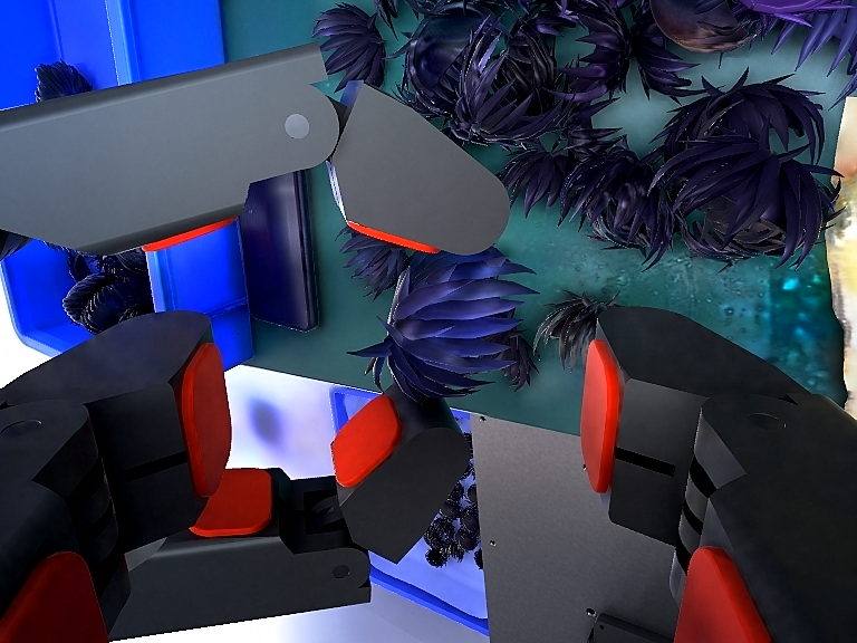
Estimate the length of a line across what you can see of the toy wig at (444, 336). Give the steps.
True size ≈ 5.6 cm
Edges: (408, 395), (498, 251)
Apparent size = √((498 - 408)² + (395 - 251)²) = 170 px
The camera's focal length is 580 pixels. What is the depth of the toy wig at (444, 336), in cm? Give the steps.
Distance from the camera = focal length · true size / apparent size = 580 · 5.6 / 170 = 19.1 cm
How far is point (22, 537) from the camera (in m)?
0.078
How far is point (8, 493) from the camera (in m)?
0.086
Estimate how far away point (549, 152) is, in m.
0.321
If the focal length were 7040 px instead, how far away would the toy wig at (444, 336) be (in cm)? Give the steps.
Distance from the camera = focal length · true size / apparent size = 7040 · 5.6 / 170 = 231.9 cm
